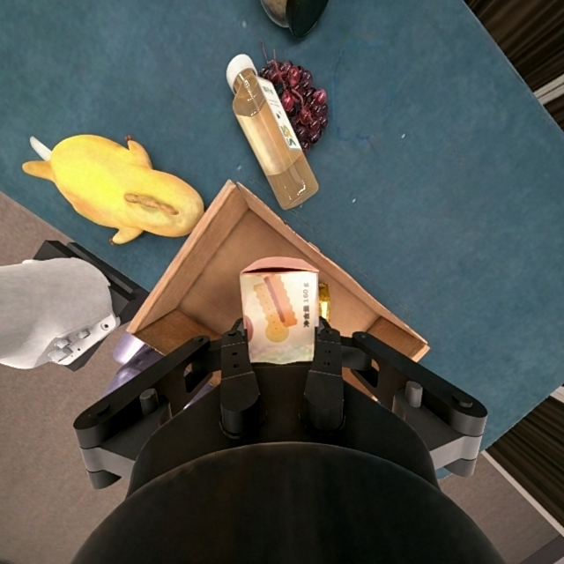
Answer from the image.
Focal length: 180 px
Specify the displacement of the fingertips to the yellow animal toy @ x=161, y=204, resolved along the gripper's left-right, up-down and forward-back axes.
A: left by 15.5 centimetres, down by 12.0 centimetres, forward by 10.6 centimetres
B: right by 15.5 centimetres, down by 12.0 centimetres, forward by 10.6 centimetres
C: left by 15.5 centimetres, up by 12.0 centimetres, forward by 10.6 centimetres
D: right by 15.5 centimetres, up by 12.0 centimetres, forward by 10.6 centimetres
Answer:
C
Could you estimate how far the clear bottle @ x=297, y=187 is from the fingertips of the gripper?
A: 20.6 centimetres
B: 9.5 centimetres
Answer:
A
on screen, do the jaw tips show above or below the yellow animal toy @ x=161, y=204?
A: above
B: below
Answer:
B
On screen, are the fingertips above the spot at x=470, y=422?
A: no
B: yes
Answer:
B
